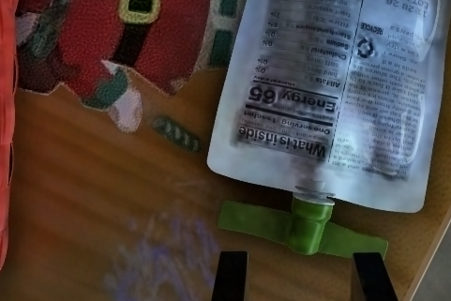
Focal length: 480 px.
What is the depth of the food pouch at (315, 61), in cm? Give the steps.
Real size ≈ 8.0 cm
Opposite edges: (233, 47), (443, 83)
Size in pixels = √((443 - 233)² + (83 - 47)²) = 213 px
Distance = focal length · real size / size in pixels = 480 · 8.0 / 213 = 18.0 cm
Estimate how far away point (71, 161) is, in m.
0.179
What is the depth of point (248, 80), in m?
0.176
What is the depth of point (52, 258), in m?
0.179
